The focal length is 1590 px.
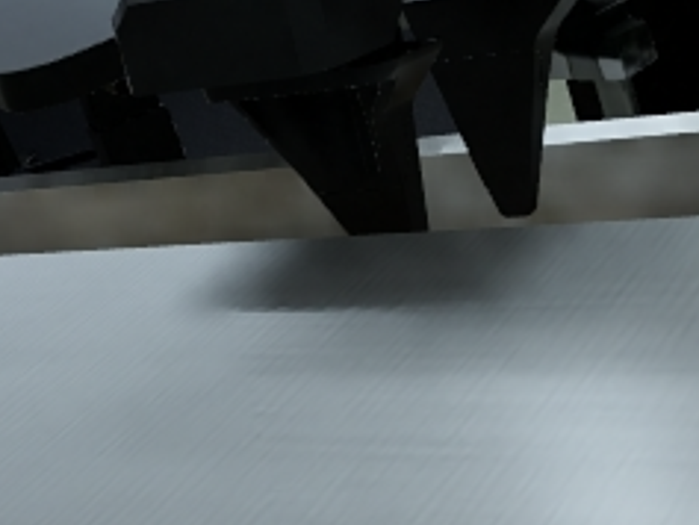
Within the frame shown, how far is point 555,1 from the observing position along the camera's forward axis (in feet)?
1.508

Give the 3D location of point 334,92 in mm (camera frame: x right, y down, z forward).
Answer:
(-4, -44, 413)

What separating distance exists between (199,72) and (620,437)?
0.491ft

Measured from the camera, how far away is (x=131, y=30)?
377mm

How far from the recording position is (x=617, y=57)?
579 millimetres

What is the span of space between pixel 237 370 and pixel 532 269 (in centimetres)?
6.7

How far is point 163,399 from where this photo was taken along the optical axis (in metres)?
0.342

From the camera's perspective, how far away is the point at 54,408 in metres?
0.356

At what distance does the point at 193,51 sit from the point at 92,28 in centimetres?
19.5

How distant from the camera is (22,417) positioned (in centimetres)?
35.8

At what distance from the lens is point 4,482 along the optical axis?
0.330 metres

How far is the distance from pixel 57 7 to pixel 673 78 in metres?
0.289

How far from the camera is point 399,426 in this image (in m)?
0.298

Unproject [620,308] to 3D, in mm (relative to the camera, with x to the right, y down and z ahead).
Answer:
(54, 9, 314)

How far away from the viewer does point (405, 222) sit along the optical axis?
0.419 meters

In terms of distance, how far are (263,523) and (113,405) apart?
77 millimetres

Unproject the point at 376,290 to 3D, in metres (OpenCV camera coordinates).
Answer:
(0.006, 0.006, 0.360)
